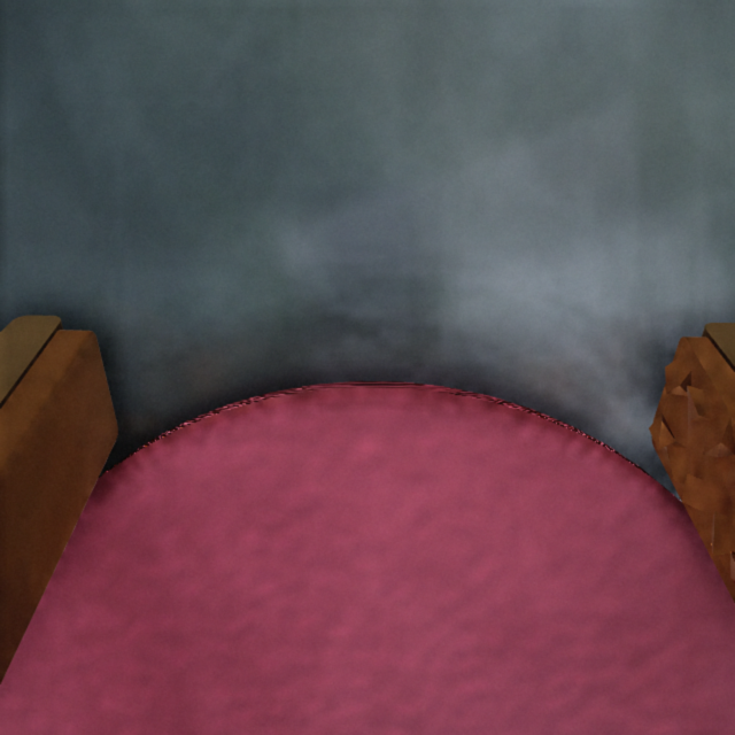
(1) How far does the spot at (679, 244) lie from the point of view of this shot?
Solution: 7.0 cm
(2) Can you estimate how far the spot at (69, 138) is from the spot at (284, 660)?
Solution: 5.6 cm
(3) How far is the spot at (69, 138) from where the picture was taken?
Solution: 6.8 cm
